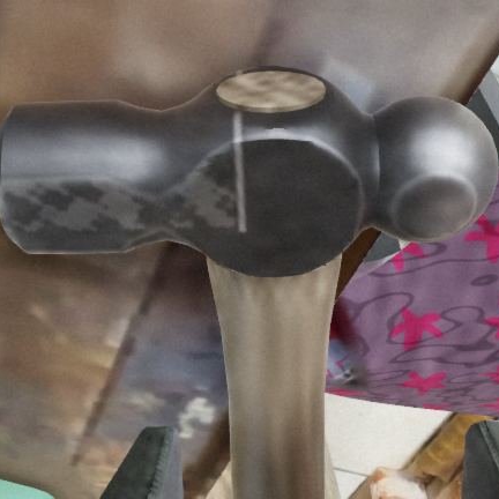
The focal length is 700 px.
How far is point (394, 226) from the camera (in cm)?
9.5
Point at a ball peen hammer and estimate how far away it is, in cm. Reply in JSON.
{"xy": [283, 174], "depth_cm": 8.8}
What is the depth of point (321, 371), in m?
0.122
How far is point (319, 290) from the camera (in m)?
0.107
